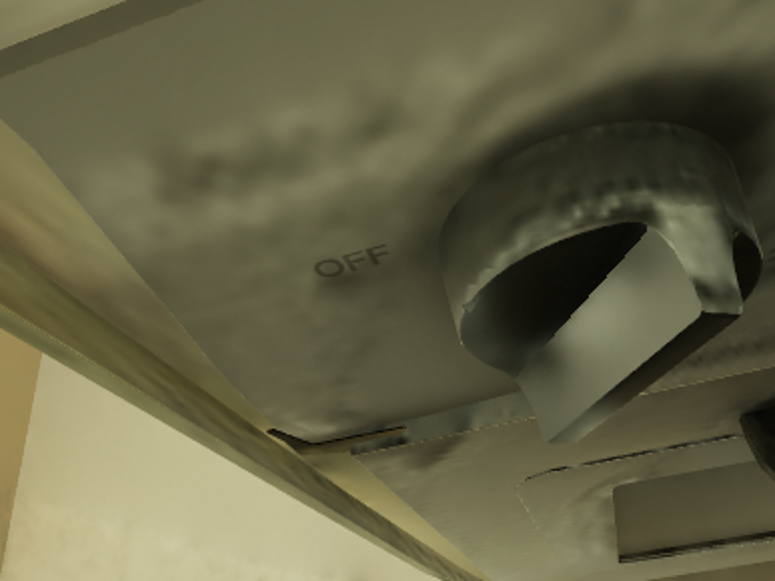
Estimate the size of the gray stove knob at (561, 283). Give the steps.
True span ≈ 3.9 cm
Opposite edges: (470, 354), (730, 156)
Span in pixels = √((730 - 470)² + (354 - 156)²) = 327 px
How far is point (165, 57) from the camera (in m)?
0.062
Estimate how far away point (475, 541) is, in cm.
24.5
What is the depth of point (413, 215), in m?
0.086
